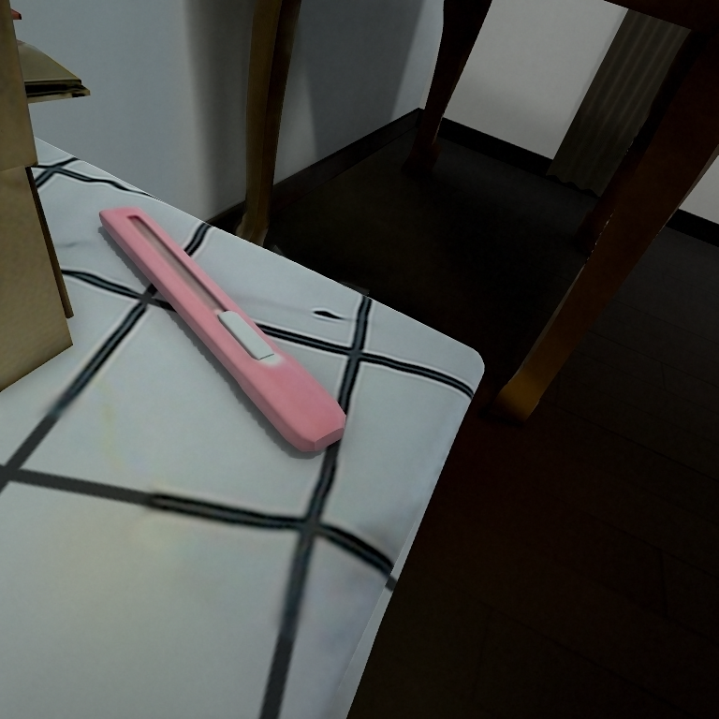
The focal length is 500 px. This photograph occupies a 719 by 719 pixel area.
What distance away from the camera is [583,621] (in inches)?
28.07

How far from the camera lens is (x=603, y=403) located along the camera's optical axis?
110.8 centimetres

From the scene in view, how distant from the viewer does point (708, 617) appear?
769 millimetres

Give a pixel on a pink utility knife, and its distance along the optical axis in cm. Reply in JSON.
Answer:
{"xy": [270, 369], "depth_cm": 14.8}

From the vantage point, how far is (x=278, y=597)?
112 millimetres

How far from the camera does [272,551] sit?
0.392 ft

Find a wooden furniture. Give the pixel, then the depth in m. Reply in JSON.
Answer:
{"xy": [646, 192], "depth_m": 0.674}

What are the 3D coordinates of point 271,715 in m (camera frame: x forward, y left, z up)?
(0.096, 0.017, -0.069)

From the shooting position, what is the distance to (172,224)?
0.706 ft

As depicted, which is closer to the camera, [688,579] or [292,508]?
[292,508]

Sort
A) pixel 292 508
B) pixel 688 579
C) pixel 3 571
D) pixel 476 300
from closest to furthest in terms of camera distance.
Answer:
pixel 3 571, pixel 292 508, pixel 688 579, pixel 476 300

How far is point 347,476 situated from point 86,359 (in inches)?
3.38

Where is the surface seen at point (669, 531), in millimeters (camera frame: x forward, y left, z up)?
(879, -550, -305)

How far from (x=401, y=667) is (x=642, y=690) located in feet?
1.103

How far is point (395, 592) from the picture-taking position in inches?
26.64

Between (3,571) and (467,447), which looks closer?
(3,571)

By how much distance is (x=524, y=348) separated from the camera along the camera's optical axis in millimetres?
1194

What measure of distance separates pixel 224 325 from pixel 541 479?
0.855 meters

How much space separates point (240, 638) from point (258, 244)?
1038 mm
